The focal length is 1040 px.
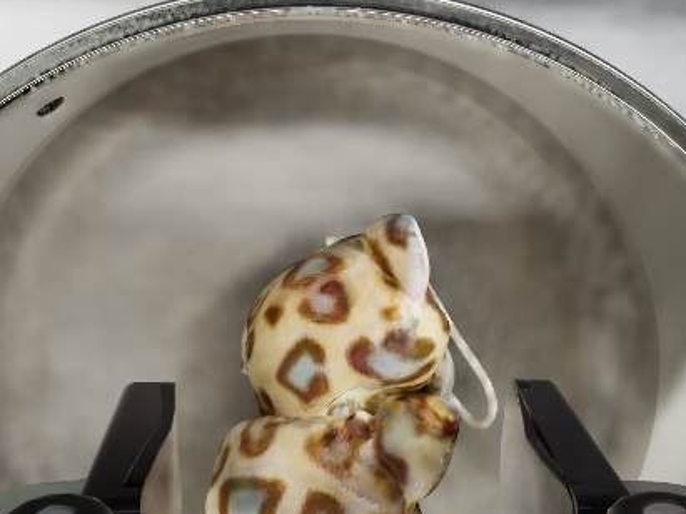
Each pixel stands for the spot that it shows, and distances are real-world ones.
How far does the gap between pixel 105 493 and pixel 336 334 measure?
47 millimetres

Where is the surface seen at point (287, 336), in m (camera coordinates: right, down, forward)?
(-0.008, 0.012, 0.152)

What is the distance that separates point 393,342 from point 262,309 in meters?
0.02

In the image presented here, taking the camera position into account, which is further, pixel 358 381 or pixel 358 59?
pixel 358 59

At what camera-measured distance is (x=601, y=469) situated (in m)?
0.12

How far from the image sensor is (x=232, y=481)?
0.15 metres

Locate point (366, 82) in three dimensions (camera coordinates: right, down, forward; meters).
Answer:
(0.004, -0.029, 0.171)

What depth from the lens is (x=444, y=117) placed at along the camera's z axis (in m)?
0.17

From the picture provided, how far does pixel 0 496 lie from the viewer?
11.6cm

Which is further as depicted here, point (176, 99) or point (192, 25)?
point (176, 99)

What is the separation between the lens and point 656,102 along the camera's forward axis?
0.12 metres

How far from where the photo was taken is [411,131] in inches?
6.88

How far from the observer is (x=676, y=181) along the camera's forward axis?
12.7 cm

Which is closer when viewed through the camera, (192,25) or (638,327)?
(192,25)

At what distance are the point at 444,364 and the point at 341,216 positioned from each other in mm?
31

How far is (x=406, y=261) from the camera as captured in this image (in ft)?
0.49

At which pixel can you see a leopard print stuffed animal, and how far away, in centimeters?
(344, 474), 14.7 centimeters

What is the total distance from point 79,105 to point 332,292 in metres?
0.05
